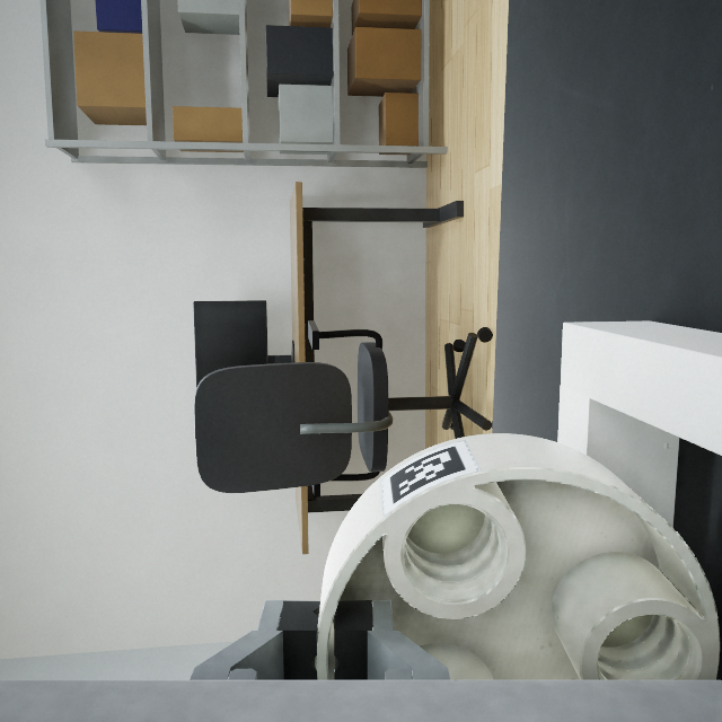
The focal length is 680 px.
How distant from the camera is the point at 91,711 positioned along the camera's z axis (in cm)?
12.2

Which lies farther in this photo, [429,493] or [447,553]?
[447,553]

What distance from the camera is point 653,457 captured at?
0.201 m

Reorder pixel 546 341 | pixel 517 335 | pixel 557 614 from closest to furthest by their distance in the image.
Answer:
pixel 557 614 → pixel 546 341 → pixel 517 335

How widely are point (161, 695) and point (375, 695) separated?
3.9cm

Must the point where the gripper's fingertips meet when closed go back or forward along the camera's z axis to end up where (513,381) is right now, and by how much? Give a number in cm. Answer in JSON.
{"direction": "forward", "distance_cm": 15.3}

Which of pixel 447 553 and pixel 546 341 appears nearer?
pixel 447 553

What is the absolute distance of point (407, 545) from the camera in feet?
0.592

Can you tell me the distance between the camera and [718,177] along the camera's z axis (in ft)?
0.597

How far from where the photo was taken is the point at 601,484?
159mm

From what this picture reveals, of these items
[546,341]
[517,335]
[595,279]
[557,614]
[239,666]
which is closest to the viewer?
[239,666]

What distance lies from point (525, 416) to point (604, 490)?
0.543ft

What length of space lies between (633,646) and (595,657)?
3.2cm

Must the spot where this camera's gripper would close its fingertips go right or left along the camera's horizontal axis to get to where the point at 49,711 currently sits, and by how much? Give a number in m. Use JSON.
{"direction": "left", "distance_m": 0.047}

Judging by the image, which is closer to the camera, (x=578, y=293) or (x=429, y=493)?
(x=429, y=493)

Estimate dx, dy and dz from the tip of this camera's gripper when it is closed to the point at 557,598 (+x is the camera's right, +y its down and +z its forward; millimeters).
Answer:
(63, -5, 3)

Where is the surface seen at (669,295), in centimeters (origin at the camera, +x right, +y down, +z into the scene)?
(9.3, -2.0, 20.5)

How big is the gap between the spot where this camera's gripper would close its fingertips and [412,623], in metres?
0.025

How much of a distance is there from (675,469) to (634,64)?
0.130 meters

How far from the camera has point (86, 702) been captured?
12.5cm

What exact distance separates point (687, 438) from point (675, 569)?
1.81 inches

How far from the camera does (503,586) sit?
0.537 feet

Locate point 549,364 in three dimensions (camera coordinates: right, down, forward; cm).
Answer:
(8.1, 0.2, 29.4)

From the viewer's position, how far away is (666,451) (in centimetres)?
20.1

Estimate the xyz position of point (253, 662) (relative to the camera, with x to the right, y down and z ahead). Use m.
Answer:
(-0.024, 0.068, 0.155)

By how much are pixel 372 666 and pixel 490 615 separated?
0.145 feet

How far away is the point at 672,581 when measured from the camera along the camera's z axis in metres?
0.182
